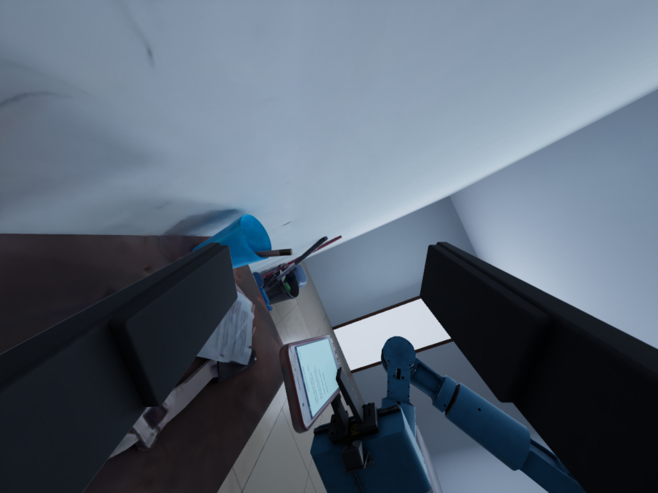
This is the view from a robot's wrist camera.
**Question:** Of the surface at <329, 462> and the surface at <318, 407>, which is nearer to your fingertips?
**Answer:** surface at <318, 407>

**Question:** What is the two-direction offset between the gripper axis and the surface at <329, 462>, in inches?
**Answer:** 0.1 to the right and 13.5 down

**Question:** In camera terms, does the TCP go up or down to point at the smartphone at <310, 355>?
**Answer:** down

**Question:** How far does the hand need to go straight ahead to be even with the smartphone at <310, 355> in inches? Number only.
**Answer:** 4.7

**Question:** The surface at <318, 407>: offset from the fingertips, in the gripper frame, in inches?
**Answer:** 0.4 to the left, 7.9 down and 3.0 forward

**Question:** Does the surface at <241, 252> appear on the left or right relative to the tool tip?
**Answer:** left

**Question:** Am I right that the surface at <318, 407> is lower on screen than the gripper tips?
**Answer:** yes

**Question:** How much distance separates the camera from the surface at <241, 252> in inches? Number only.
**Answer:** 11.0

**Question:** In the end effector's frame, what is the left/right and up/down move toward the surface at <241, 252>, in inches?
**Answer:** 4.6 to the left and 2.6 down

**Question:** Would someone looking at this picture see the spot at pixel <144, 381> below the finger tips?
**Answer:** yes

